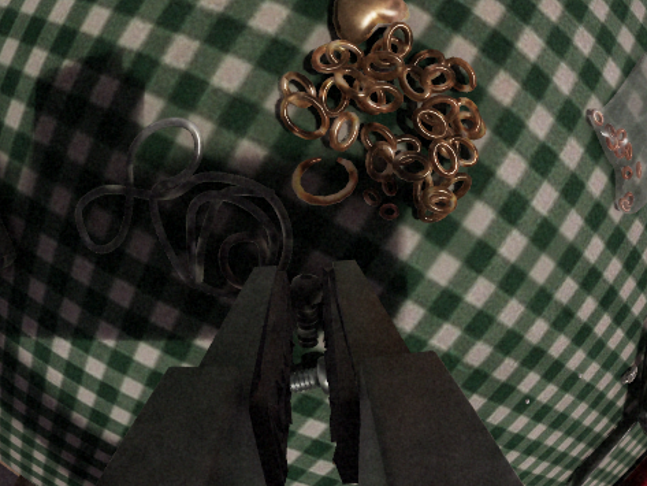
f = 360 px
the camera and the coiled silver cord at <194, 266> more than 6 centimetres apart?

Yes

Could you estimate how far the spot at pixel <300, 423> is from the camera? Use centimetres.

10.7 centimetres

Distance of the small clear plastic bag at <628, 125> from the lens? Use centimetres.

7.8 centimetres

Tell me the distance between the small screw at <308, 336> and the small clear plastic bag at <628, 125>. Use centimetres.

11.1 centimetres

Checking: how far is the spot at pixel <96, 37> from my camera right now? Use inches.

2.8 inches

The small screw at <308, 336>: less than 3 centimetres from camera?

No

